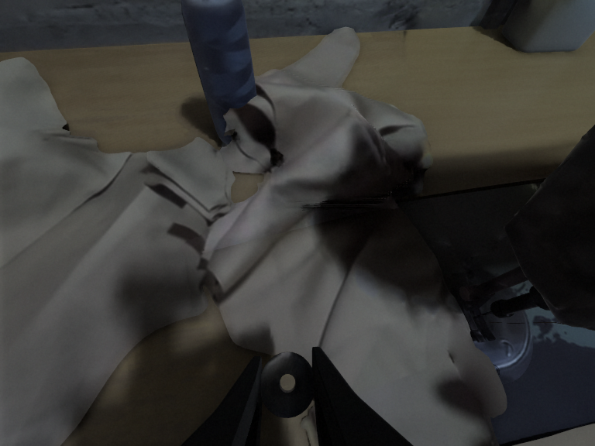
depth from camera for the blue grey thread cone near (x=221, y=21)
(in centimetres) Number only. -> 15.2
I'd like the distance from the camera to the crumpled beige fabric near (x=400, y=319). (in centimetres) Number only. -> 16.5
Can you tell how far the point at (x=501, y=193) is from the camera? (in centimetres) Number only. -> 22.3
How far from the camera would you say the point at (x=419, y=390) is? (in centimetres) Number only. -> 14.7
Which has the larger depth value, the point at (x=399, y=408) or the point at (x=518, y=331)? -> point at (x=518, y=331)
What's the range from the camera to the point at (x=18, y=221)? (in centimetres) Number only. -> 15.9
